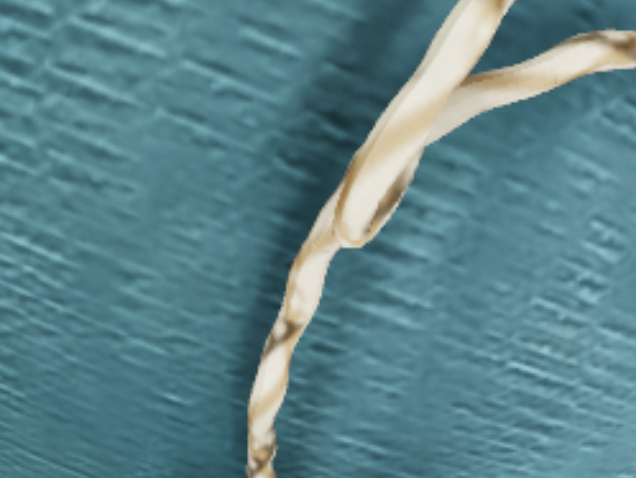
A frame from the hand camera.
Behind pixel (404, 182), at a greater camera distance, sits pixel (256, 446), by 1.3 inches.
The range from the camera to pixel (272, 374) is 3.4 inches.
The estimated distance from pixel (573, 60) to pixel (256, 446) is 2.9 inches.
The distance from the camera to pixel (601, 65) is 2.5 inches.
